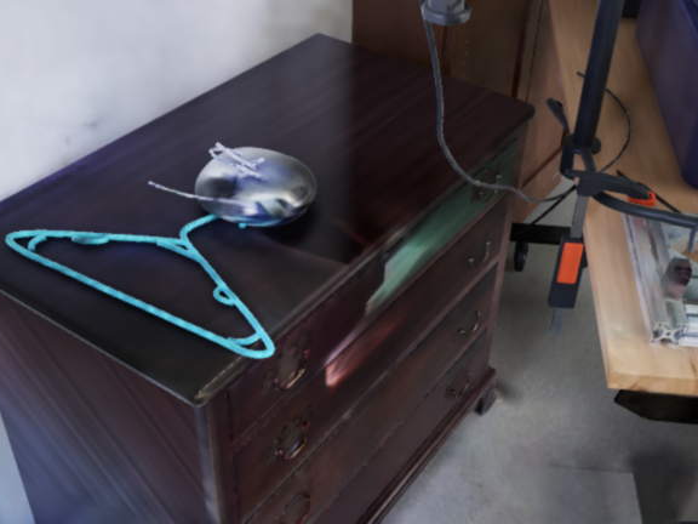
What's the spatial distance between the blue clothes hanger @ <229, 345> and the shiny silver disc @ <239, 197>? About 26cm.
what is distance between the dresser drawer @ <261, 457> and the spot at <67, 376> About 28cm.
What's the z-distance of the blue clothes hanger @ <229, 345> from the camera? About 105cm.
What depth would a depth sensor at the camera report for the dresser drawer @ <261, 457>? About 120cm.
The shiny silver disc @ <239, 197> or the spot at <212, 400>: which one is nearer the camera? The spot at <212, 400>.
